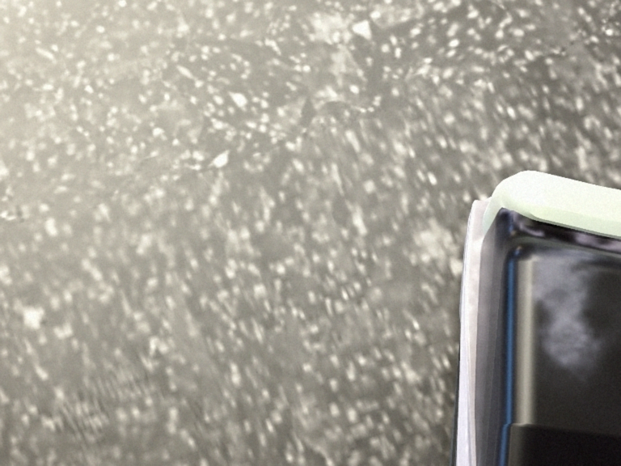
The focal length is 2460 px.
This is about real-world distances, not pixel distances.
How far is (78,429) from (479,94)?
143 millimetres

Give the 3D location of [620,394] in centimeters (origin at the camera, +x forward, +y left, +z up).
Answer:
(56.0, -7.1, -3.7)

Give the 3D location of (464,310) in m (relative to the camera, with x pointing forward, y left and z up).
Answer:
(0.610, -0.038, -0.019)

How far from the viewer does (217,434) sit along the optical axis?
0.626 meters

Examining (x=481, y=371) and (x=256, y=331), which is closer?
(x=481, y=371)

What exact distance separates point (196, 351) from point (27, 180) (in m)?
0.064

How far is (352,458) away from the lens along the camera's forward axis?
62.7 centimetres

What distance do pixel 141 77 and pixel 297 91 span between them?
0.137 feet

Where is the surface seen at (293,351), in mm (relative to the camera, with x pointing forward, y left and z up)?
(635, 4, -31)

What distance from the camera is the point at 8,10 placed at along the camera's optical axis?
662 mm

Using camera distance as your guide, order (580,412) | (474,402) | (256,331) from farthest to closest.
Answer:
(256,331) > (474,402) > (580,412)

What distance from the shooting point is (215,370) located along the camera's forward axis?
2.073 feet

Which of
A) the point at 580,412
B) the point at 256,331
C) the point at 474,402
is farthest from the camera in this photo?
the point at 256,331

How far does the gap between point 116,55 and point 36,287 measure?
0.069 metres

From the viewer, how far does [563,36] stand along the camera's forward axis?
0.673 meters

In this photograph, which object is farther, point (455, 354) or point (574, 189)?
point (455, 354)

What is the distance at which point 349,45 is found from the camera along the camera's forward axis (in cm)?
66.7

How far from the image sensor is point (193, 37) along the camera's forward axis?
2.177ft

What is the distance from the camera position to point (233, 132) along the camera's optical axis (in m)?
0.655

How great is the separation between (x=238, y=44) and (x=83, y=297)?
0.083 metres

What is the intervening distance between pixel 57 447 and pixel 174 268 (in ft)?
0.186

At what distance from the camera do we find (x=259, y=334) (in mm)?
636
